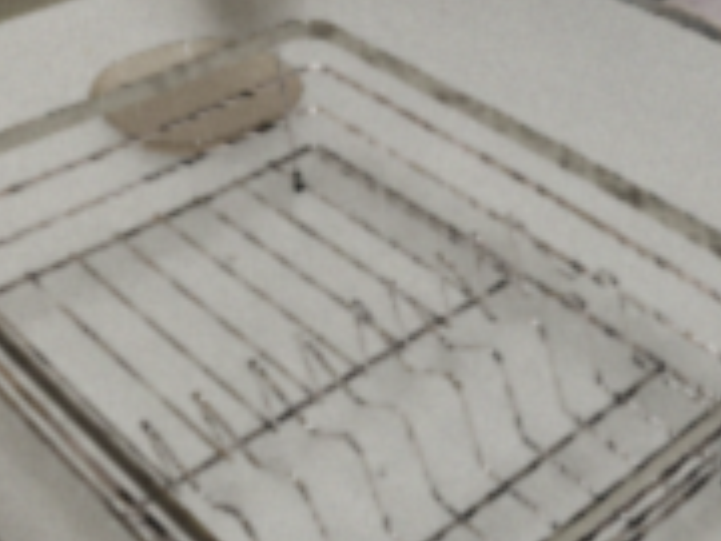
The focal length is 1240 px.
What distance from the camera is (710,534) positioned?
2.015 ft

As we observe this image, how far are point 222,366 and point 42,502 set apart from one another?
129 millimetres

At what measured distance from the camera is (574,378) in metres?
0.704

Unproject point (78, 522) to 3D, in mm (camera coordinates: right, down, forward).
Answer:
(-140, 125, 628)

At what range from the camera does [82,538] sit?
0.620 metres

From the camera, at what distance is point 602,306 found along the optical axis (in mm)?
754

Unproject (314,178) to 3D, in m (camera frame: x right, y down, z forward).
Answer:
(-0.032, -0.065, 0.867)

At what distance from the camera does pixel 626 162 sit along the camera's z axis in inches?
34.62

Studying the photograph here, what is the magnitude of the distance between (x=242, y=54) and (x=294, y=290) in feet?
0.508

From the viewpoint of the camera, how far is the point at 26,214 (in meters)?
0.836

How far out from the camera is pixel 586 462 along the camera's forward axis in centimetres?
65.3

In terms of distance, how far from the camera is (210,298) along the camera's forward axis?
0.765 metres

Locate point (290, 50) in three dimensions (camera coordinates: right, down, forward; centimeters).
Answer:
(-5.7, -18.2, 101.5)

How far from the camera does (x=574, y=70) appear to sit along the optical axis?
38.82 inches
